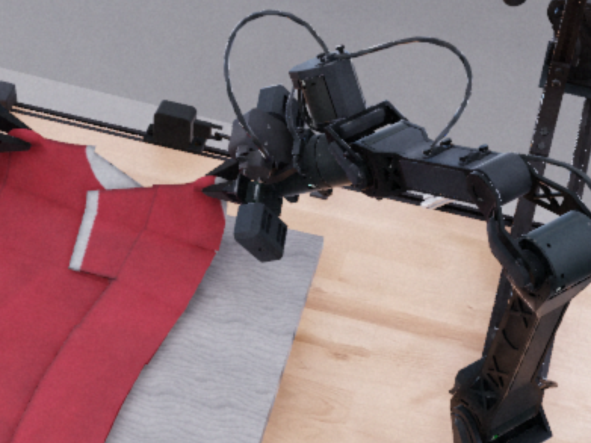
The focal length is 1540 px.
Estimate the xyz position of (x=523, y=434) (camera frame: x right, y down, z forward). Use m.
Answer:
(0.226, 0.212, 1.516)

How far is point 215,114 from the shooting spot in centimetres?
309.4

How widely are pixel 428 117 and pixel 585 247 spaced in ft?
6.118

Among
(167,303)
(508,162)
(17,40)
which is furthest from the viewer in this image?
(17,40)

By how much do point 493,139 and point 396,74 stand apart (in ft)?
0.847

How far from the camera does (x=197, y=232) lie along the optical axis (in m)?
1.657

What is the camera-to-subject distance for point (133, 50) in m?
3.199

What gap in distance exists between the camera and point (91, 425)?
5.013 feet

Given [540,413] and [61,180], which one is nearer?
[540,413]

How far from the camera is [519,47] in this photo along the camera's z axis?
3275mm

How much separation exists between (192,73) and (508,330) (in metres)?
1.866

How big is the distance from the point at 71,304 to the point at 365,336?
32.9 cm

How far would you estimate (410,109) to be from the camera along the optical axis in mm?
3134

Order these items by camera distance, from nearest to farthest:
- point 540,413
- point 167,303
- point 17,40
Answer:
1. point 540,413
2. point 167,303
3. point 17,40

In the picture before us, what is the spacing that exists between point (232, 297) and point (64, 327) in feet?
0.591

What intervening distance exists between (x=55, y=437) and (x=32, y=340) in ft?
0.409

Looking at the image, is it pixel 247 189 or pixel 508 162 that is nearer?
pixel 508 162

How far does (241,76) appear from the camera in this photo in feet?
10.394

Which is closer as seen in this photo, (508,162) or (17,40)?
(508,162)

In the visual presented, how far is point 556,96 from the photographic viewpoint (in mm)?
1620

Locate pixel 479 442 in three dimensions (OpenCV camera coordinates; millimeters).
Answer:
(179, 214, 1481)

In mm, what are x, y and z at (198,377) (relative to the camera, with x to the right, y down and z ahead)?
(-99, 160, 1582)

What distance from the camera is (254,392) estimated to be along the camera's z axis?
157.3 cm
